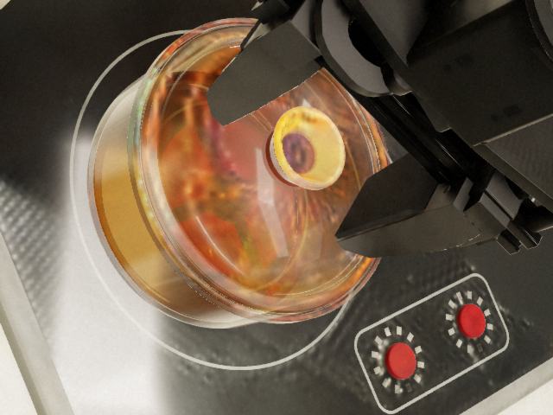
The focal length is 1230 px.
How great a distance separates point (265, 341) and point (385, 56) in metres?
0.130

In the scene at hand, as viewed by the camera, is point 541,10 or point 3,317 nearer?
point 541,10

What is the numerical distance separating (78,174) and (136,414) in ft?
0.231

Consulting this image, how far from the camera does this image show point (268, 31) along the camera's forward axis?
0.285 metres

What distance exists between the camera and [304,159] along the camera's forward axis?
0.336 metres

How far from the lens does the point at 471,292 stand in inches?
17.01

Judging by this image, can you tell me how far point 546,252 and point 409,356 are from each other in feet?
0.278

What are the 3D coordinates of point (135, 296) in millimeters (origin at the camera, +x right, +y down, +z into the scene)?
(-41, 26, 355)

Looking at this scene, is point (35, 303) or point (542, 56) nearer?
point (542, 56)

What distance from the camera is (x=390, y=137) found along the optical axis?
0.428m

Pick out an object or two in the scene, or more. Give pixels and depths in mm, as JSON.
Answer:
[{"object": "amber pot", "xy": [119, 229], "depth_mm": 337}]

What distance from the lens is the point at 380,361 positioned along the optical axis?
15.81 inches

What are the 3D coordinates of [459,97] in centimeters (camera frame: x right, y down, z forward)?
(4.0, -2.4, 27.3)

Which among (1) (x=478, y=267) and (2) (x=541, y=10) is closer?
(2) (x=541, y=10)

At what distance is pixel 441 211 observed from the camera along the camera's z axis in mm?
300

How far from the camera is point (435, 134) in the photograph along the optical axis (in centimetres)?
29.8

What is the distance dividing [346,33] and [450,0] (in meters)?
0.025

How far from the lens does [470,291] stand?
0.432m
